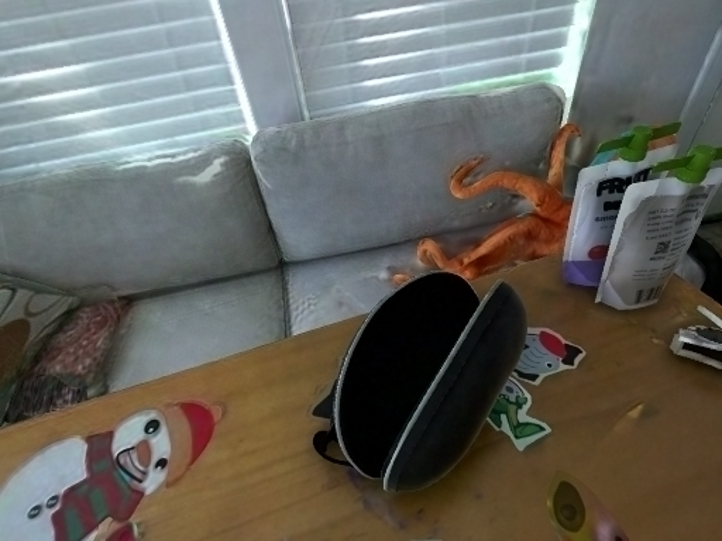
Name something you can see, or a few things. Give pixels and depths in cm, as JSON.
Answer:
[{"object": "black glasses case", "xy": [387, 392], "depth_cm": 28.1}, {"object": "red scarf", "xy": [71, 343], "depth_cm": 101.7}, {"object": "white sunglasses", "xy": [700, 331], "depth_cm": 28.3}]

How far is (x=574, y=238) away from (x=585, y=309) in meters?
0.06

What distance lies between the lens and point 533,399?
27.1 centimetres

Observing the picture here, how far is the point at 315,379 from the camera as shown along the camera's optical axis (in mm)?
302

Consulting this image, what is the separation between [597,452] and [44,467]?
36.9 cm

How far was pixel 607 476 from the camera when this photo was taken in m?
0.23

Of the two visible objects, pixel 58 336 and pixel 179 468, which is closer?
pixel 179 468

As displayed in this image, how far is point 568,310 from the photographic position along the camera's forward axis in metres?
0.32

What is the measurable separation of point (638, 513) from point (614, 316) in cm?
14.7

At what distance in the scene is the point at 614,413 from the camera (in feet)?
0.84

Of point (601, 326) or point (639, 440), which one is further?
point (601, 326)

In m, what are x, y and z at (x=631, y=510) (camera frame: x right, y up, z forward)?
(0.150, -0.133, 0.217)

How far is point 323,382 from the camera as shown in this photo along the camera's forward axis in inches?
11.77

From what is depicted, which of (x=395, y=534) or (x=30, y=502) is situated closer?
(x=395, y=534)

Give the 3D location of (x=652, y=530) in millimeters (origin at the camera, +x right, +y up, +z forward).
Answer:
(156, -139, 210)

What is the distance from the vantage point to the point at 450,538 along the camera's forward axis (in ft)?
0.71

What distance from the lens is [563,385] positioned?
27.6cm

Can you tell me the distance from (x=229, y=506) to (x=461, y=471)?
0.477 ft
